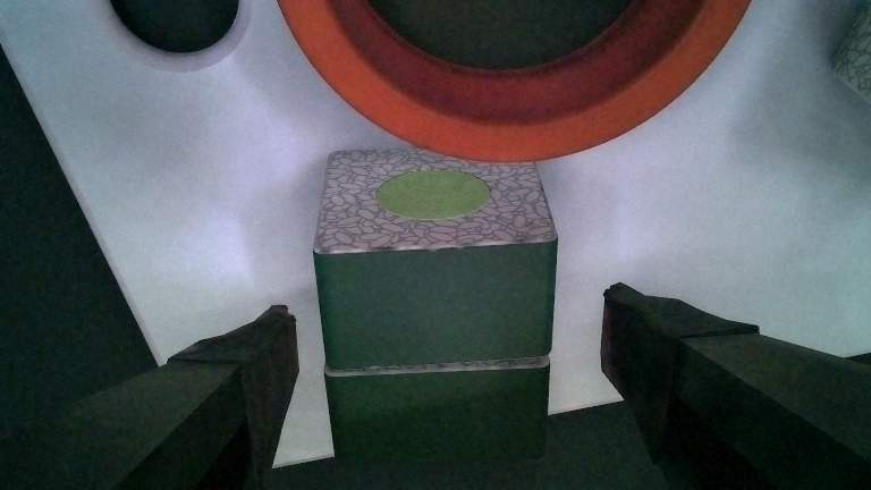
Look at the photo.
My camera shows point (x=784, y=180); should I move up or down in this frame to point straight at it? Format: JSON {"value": "up"}
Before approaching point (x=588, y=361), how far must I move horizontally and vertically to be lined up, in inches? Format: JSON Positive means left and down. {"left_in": -1.2, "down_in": 1.2}
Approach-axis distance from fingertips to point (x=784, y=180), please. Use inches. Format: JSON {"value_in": 0.9}
